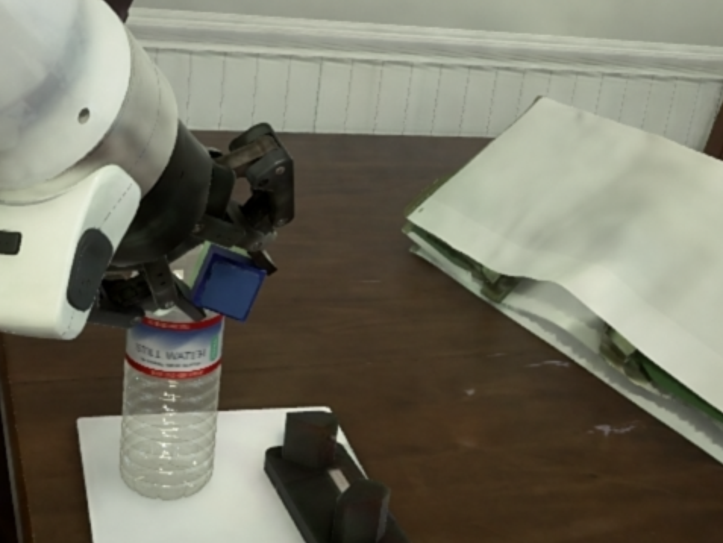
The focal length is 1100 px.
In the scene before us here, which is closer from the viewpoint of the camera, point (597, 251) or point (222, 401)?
point (222, 401)

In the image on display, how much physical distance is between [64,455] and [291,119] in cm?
99.5

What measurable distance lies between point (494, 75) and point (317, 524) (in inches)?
47.85

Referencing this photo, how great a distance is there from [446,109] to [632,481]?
3.399 ft

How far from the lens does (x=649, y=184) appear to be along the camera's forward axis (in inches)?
42.49

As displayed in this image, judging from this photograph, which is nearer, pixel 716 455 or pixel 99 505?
pixel 99 505

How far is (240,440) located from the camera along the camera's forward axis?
830mm

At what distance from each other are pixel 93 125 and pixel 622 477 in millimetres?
595

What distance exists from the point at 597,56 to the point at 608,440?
106.8cm

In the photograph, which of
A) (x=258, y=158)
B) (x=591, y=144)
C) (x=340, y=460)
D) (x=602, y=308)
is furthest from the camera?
(x=591, y=144)

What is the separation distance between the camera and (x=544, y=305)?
1088mm

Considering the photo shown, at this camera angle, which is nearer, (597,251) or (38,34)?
(38,34)

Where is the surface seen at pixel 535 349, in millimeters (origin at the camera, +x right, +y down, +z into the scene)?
(169, 76, 1065)

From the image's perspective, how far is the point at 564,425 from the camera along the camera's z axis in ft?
3.047

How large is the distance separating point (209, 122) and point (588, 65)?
2.134ft

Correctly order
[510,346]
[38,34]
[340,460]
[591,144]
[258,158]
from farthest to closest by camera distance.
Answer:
[591,144] → [510,346] → [340,460] → [258,158] → [38,34]

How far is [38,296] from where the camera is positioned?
1.345ft

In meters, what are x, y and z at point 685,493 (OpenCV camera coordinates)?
(0.251, 0.172, 0.850)

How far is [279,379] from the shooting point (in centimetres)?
94.3

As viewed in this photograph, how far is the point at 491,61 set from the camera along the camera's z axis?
178.3 cm

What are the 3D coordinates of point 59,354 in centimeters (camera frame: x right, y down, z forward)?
(-25.8, 7.1, 93.9)

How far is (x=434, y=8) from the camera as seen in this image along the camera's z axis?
1.725 metres

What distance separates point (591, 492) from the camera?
32.88 inches
